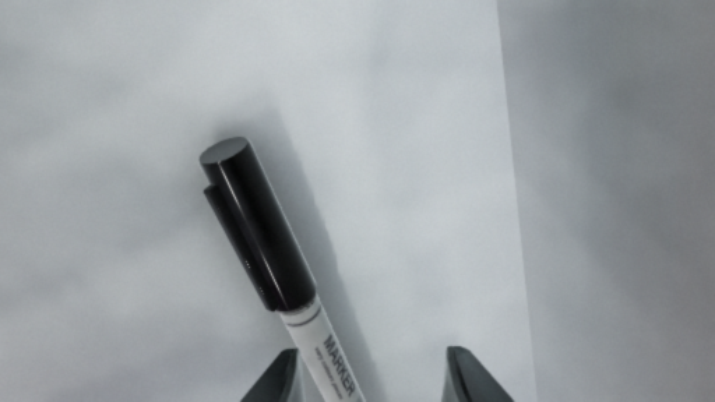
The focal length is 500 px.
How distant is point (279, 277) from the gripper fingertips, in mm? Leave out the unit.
36
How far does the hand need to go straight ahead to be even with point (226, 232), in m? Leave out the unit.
0.026
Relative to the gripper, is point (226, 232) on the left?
yep
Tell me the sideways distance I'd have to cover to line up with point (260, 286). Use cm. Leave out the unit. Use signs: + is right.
-2.6
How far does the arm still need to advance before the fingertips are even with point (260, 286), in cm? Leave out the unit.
2.7
